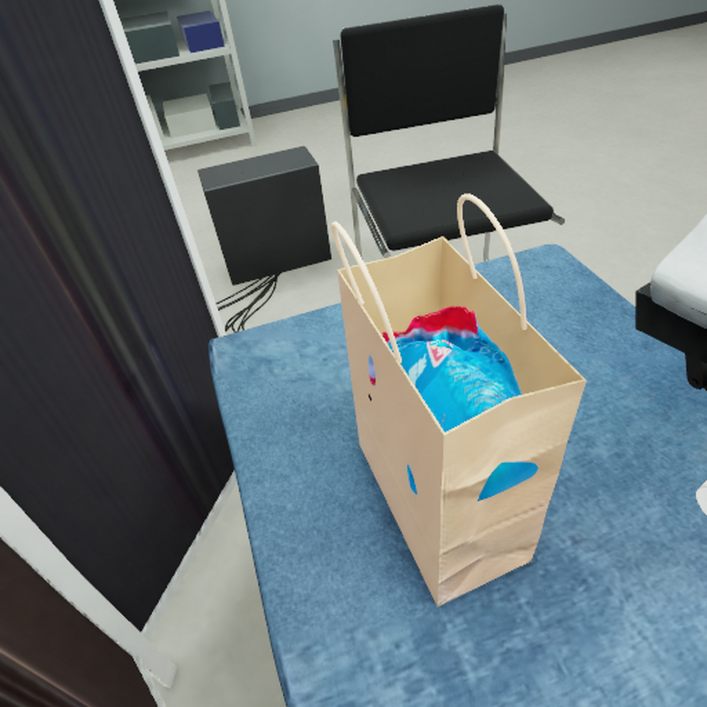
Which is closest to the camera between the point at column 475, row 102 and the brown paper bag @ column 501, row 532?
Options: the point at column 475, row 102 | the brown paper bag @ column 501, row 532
the brown paper bag @ column 501, row 532
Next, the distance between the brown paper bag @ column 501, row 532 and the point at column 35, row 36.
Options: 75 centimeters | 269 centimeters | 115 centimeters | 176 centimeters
75 centimeters
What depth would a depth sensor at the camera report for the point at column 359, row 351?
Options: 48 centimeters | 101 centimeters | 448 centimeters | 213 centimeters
48 centimeters
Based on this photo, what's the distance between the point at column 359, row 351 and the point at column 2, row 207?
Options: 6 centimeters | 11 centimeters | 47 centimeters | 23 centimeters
47 centimeters
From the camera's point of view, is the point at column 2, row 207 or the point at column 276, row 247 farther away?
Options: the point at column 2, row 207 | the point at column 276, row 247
the point at column 276, row 247
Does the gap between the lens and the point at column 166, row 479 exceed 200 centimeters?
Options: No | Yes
No
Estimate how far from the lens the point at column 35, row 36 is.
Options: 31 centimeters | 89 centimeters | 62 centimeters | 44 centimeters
62 centimeters
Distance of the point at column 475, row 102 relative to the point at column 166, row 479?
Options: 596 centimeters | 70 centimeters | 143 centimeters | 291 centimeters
143 centimeters
